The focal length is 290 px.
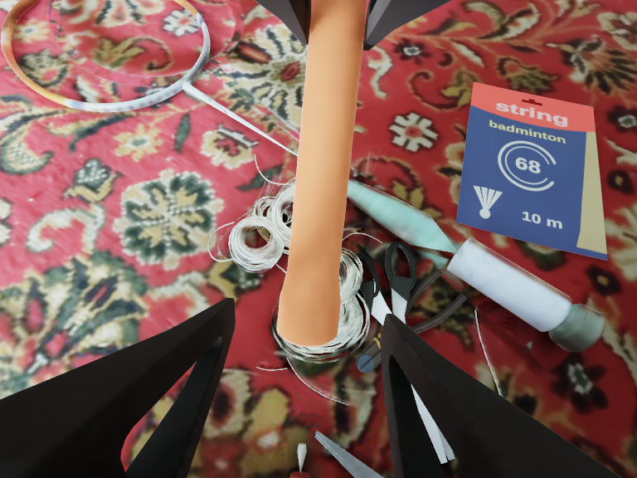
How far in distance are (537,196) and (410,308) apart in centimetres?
16.6

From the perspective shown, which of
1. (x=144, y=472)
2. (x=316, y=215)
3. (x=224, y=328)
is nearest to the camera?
(x=144, y=472)

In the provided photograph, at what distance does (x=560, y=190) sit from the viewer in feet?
0.893

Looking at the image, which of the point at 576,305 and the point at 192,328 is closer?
the point at 192,328

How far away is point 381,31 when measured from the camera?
0.109 m

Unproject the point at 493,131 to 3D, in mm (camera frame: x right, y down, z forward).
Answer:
(177, -108, 295)

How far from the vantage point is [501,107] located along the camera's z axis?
311mm

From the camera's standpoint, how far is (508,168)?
10.99 inches

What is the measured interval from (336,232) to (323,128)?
44 mm

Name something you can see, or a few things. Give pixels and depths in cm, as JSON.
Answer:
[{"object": "white string coils", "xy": [277, 226], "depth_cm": 23.0}, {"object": "orange handle", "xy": [327, 100], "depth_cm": 11.9}, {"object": "blue string packet", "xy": [553, 197], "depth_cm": 27.0}, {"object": "black handled scissors", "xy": [398, 295], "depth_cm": 22.6}, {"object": "white cylinder", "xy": [531, 295], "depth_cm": 20.4}, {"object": "small scissors", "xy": [358, 468], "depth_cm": 19.0}]

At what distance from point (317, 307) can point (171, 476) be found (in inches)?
2.75

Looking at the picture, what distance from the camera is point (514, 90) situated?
1.049 feet

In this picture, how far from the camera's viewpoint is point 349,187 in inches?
9.78

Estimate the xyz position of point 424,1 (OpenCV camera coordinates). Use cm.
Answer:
(2.9, -6.6, 8.2)

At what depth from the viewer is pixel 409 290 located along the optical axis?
0.225 metres

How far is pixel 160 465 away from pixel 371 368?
156 millimetres

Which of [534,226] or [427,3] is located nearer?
[427,3]

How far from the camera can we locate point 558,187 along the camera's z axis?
10.75 inches
